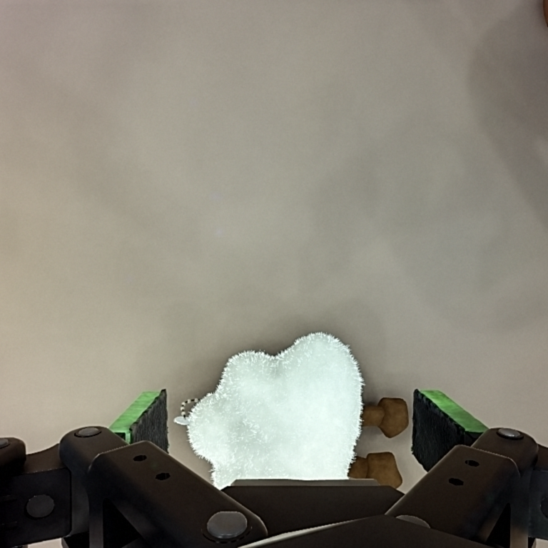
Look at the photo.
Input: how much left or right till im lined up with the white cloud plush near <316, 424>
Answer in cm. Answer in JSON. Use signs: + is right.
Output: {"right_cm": 1.3}
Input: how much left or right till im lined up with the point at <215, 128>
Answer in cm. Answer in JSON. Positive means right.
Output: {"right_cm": -3.7}
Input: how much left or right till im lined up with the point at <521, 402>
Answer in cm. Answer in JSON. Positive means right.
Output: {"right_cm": 12.9}
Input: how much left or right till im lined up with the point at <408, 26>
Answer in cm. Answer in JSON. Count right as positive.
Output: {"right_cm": 6.7}
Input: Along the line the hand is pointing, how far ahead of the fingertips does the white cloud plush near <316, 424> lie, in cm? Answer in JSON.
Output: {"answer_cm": 2.6}
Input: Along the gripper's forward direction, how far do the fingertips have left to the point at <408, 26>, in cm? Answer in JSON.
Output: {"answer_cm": 6.6}
